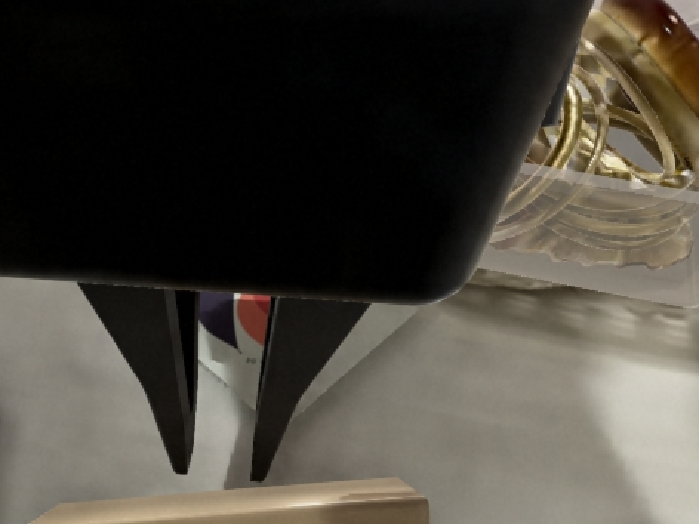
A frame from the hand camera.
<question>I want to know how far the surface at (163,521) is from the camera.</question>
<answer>The camera is 10.8 centimeters from the surface at (163,521).</answer>
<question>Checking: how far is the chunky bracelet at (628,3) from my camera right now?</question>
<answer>It's roughly 23.3 centimeters from the lens.</answer>
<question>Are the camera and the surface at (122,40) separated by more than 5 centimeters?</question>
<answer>no</answer>
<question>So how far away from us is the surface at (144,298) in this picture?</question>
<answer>It's about 11.5 centimeters away.</answer>
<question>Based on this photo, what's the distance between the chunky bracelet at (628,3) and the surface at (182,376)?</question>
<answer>About 18.0 centimeters apart.</answer>
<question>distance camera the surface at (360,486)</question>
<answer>Maybe 12.8 centimeters.</answer>
